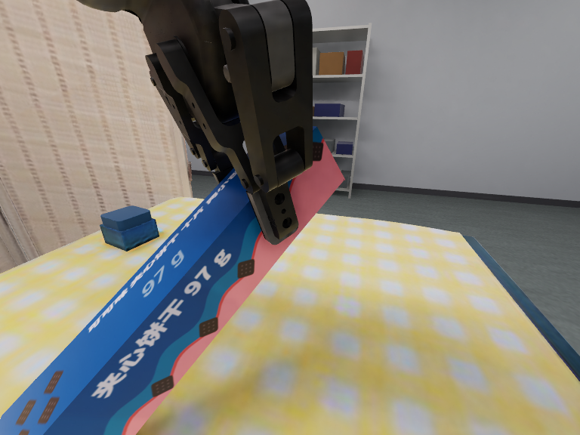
Camera distance of the dark blue box at <140, 225>? Round it. Spell it out.
Forty-three centimetres.

How much more distant than pixel <275, 56> is pixel <146, 8>? Round it. Spell it out.
Three centimetres.

Out of pixel <83, 427> and pixel <277, 45>, which one is the farther away?
Pixel <83, 427>.

Measure pixel <275, 56> to the dark blue box at <140, 225>, straight line. Round it. Spell it out.
Forty-five centimetres.

